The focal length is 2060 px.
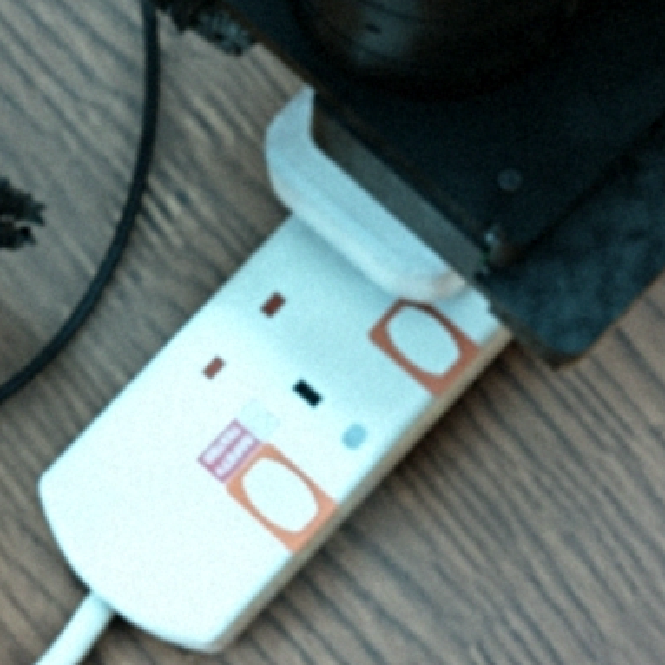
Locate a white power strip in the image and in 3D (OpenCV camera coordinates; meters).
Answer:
[151,516], at (-0.045, 0.046, 0.515)

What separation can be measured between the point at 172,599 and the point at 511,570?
0.090 metres

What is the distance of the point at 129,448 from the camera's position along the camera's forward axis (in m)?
0.519

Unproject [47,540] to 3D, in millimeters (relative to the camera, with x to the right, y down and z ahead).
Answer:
(-75, 55, 544)

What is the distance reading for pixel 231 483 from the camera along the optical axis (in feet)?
1.691

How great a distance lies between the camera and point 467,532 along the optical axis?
0.540 meters

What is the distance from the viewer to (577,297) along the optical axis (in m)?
0.393

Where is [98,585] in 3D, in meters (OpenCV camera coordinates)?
(-0.058, 0.063, 0.512)

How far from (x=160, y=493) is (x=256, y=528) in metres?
0.026

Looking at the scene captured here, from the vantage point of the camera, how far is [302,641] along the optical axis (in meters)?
0.535

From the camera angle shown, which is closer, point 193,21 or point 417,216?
point 193,21

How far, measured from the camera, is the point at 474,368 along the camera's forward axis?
537mm

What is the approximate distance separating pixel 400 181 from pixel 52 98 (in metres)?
0.214

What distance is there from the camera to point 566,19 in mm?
379

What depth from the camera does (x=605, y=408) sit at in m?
0.547

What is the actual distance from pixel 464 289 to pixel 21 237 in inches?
4.58

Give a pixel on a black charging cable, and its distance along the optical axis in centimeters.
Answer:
[150, 127], 56.5 centimeters

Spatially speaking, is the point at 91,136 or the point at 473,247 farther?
the point at 91,136

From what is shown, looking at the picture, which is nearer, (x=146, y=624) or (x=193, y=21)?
(x=193, y=21)
